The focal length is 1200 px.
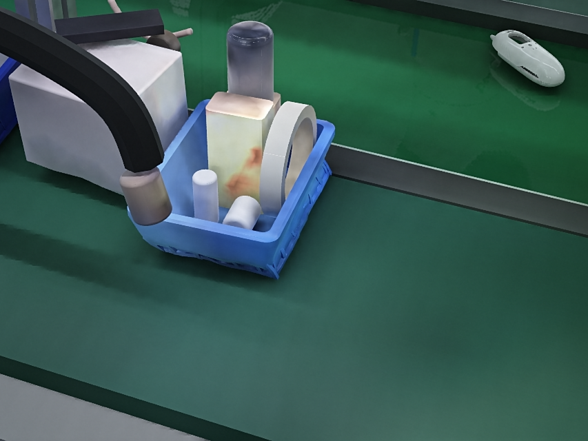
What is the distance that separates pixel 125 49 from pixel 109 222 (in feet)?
0.479

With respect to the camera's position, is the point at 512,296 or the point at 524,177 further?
the point at 524,177

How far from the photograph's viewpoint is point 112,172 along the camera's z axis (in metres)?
0.991

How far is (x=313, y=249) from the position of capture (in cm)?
97.5

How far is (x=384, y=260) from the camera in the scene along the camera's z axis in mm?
964

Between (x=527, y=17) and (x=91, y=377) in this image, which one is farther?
(x=527, y=17)

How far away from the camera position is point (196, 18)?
1.306 meters

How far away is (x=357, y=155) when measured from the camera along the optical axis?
3.527ft

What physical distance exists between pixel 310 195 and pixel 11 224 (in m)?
0.250

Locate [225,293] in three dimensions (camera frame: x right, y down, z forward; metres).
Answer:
(-0.053, 0.057, 0.932)

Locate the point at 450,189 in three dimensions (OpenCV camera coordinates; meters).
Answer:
(0.136, -0.027, 1.036)

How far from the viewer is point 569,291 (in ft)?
3.073

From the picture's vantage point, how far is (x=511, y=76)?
121.6cm

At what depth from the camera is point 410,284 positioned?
94.1 cm

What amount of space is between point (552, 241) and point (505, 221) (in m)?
0.044

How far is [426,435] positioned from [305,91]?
1.541ft

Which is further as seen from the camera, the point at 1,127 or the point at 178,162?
the point at 1,127
